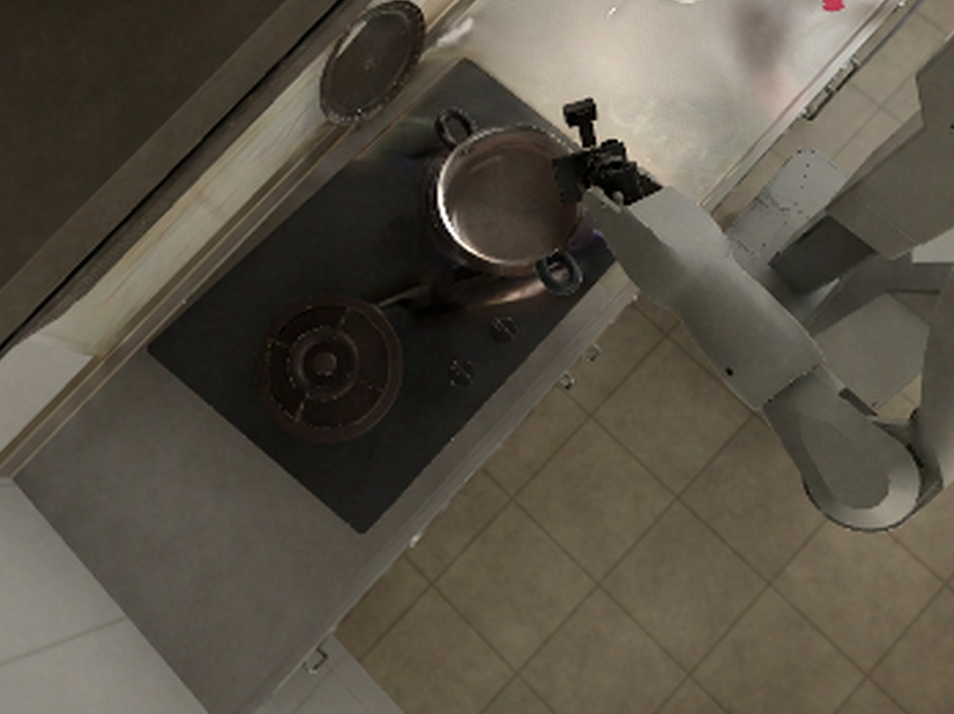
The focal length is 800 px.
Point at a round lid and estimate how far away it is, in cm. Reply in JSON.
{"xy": [397, 47], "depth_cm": 139.7}
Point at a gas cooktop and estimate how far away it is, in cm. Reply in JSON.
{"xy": [373, 263], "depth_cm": 140.5}
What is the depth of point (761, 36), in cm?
145.4
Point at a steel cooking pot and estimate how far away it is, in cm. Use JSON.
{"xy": [501, 181], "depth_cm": 135.9}
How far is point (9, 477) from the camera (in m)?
1.374
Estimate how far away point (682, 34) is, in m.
1.466
